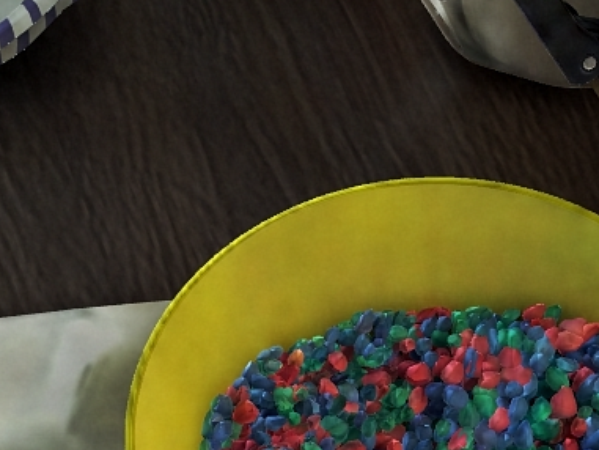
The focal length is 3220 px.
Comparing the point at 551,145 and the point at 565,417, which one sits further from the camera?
the point at 551,145

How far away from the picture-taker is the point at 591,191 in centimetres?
104.5

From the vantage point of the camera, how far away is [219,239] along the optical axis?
1.04 meters

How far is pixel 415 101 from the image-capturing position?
1.07 meters

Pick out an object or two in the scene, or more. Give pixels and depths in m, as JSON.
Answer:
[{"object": "yellow bowl", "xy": [352, 247], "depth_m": 0.971}]

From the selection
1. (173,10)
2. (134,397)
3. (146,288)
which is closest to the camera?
(134,397)

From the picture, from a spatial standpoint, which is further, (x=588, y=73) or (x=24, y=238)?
(x=24, y=238)

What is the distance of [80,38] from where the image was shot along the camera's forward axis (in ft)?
3.60

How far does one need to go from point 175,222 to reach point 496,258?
12.5 cm

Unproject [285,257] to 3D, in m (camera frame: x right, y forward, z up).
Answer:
(-0.004, 0.964, -0.010)

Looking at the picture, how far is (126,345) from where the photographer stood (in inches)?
39.71

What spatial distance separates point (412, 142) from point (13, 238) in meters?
0.14

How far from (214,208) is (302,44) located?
75 mm

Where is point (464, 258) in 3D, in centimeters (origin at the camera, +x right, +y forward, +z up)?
(5.0, 97.5, -1.0)

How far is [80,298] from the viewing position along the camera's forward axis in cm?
103.0

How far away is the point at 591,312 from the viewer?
96.4cm

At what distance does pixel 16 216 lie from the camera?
1.05 metres

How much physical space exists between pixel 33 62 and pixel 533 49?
17.1 centimetres
